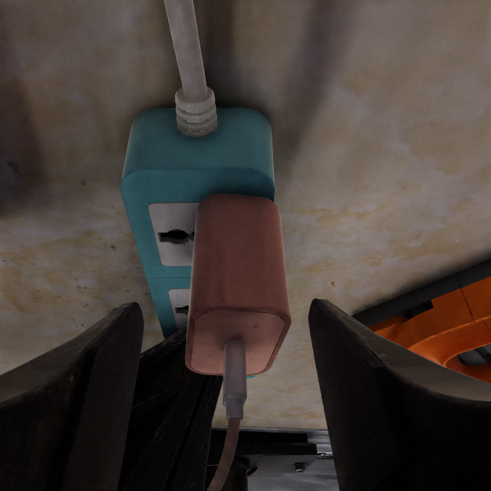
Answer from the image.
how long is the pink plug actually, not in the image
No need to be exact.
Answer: 6 centimeters
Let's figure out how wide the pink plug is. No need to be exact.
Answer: 3 centimeters
